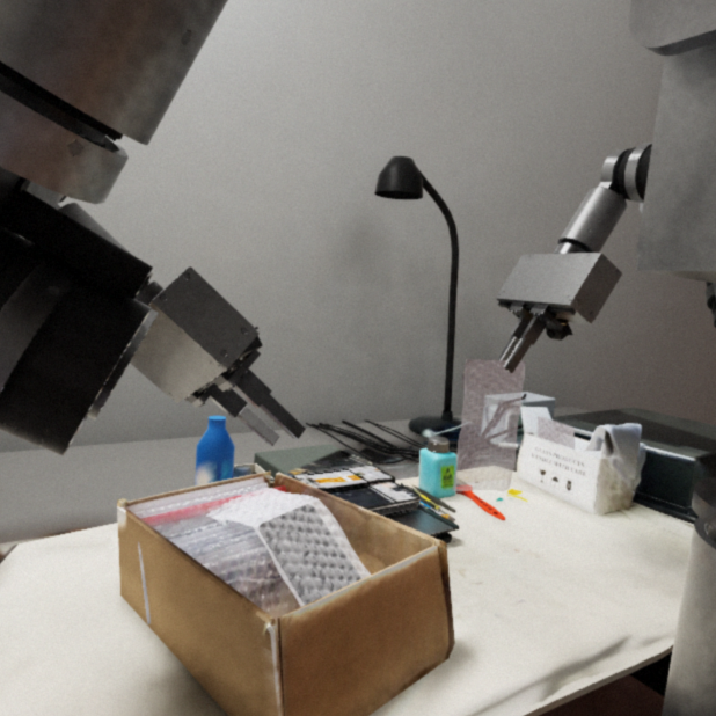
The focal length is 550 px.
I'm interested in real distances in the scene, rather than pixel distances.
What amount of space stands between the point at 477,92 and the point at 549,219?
0.458m

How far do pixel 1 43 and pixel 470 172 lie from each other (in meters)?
1.469

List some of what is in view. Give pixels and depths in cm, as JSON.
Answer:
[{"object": "open brown cardboard box", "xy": [358, 630], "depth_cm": 43.8}, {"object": "bubble wrap pouch", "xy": [489, 386], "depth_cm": 69.6}, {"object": "desk lamp", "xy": [403, 174], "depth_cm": 120.5}, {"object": "phone assembly", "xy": [331, 477], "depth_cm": 85.8}, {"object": "white box", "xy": [587, 487], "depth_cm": 90.6}]

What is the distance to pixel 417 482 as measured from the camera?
39.00 inches

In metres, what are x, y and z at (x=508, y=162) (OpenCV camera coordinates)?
(0.429, -0.558, 1.585)

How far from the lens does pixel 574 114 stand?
67.29 inches

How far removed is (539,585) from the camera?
0.663 metres

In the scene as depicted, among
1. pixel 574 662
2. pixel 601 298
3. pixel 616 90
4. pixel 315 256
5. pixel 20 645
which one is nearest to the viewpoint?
pixel 20 645

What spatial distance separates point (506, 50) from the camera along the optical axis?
1.519 metres

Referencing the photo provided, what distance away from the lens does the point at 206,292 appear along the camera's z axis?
1.389 ft

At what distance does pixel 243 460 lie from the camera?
1.044m

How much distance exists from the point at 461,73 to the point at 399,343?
72.0 cm

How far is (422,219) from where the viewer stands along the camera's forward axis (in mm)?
1445

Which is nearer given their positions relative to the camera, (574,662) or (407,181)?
(574,662)

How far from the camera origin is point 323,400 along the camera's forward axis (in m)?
1.361

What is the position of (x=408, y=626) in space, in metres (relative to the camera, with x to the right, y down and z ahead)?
(0.044, 0.233, 0.480)

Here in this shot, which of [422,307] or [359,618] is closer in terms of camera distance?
[359,618]

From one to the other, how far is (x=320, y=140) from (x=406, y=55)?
1.077 feet
